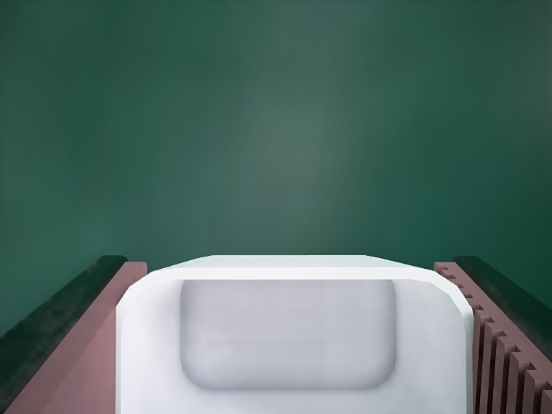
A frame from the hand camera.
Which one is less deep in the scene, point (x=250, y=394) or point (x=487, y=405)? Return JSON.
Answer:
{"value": "point (x=487, y=405)"}
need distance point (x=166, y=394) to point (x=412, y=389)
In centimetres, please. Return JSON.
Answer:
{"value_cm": 3.9}
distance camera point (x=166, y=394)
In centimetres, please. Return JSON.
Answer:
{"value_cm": 10.5}
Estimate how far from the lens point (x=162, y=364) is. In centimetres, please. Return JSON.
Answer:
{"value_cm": 10.5}
